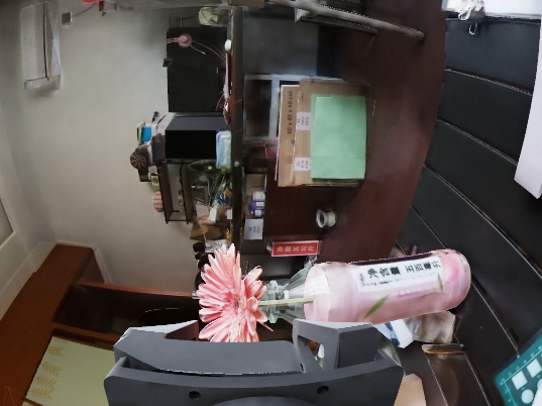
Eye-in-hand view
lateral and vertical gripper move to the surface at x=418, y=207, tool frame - Right by 22.0 cm, then up by 7.2 cm.
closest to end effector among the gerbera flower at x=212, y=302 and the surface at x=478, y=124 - The gerbera flower.
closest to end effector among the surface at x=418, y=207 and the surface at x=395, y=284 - The surface at x=395, y=284.
